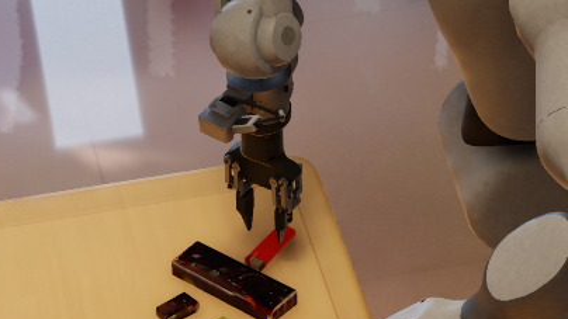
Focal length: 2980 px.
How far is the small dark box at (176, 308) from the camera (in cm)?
365.1
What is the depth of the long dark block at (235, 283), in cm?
373.1
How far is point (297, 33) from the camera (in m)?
3.334
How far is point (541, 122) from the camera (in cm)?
261.9
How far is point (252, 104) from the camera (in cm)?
334.7
